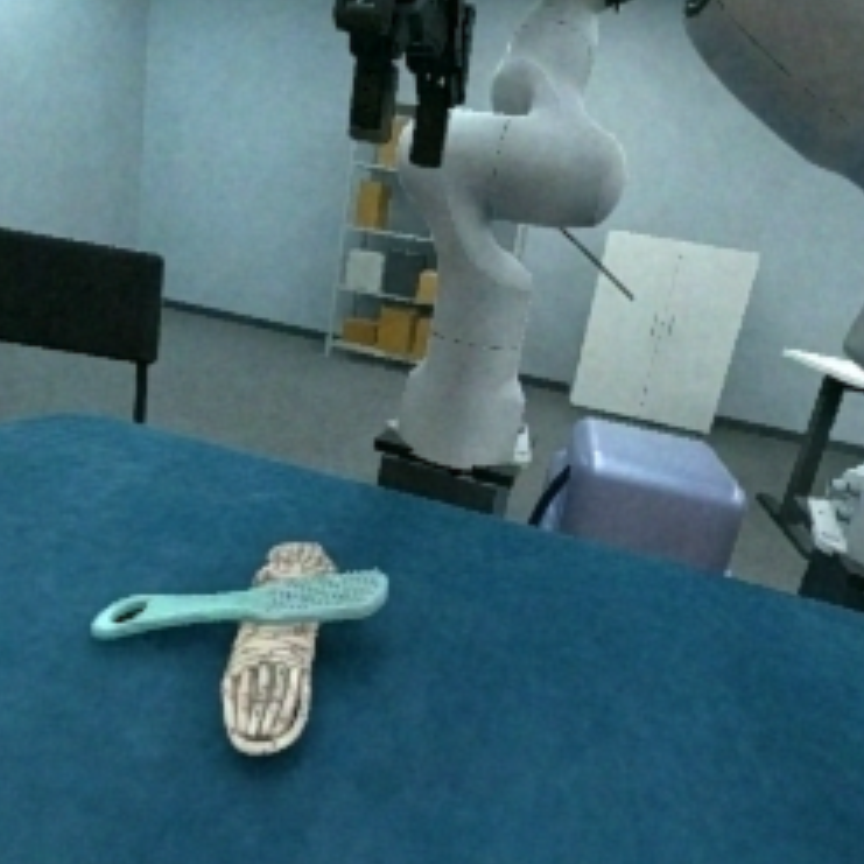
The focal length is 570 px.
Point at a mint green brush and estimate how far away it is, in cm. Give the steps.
Pixel: (330, 599)
Endpoints: (98, 618), (387, 592)
Apparent size = sqrt((387 - 98)**2 + (618 - 592)**2) = 290 px
Actual size ~ 17.2 cm
Distance = focal length * actual size / apparent size = 570 * 17.2 / 290 = 33.8 cm
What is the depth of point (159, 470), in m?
0.537
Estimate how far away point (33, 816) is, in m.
0.233
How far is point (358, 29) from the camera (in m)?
0.266
